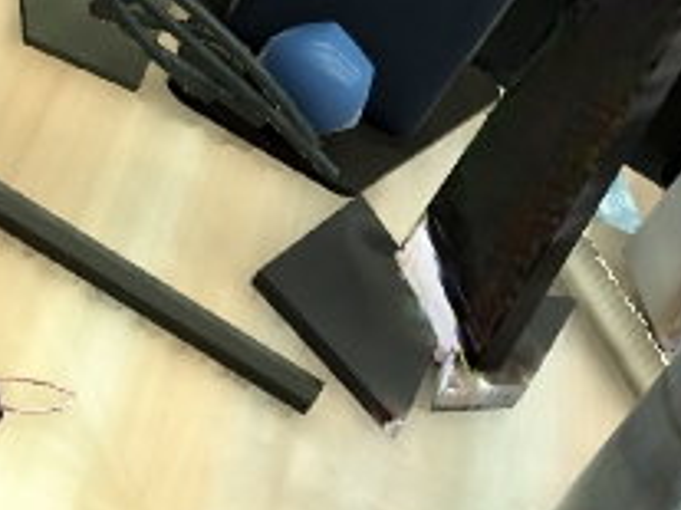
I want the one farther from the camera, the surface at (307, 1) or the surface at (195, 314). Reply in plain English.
Seen from the camera, of the surface at (307, 1) and the surface at (195, 314) the further one is the surface at (307, 1).
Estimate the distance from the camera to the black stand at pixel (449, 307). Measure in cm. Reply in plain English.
The estimated depth of the black stand at pixel (449, 307) from the camera is 78.1 cm.
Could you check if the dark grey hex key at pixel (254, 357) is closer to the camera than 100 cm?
yes
